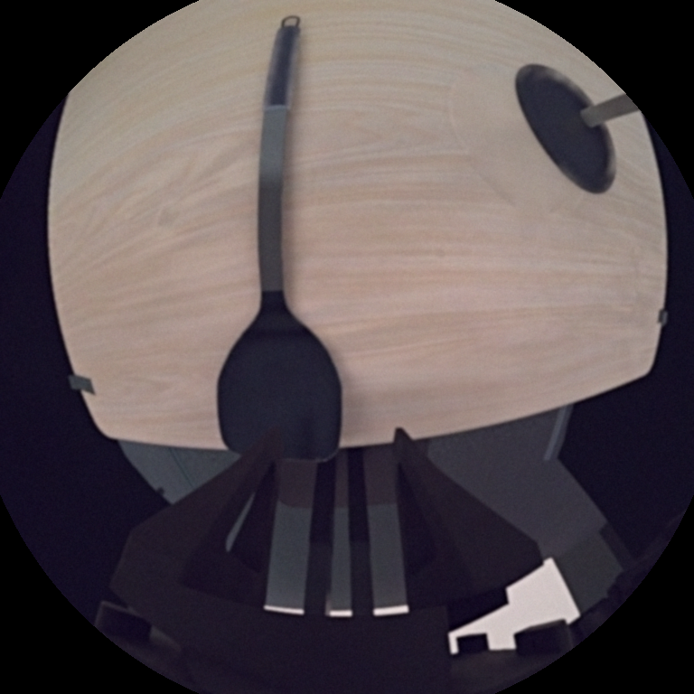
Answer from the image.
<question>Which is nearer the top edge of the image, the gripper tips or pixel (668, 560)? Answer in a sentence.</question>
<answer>The gripper tips are nearer the top of the image than pixel (668, 560).</answer>
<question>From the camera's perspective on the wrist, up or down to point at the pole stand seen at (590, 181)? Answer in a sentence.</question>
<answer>Going by the hand-eye camera, the hand must shift toward the pole stand up.</answer>
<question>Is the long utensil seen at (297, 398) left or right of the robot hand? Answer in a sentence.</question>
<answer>With the gripper as reference, the long utensil sits to the left.</answer>
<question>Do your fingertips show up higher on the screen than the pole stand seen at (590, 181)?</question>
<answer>No.</answer>
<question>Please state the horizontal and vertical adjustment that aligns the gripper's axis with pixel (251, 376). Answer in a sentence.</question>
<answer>The alignment correction needed for pixel (251, 376) in the gripper's own frame is 2.5 in to the left and 0.7 in down.</answer>
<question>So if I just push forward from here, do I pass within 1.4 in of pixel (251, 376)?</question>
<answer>No</answer>
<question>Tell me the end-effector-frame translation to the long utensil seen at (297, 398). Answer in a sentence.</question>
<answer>The TCP reaches the long utensil seen at (297, 398) after a tool-frame translation of 1.2 in to the left, 1.2 in down and 2.4 in forward.</answer>
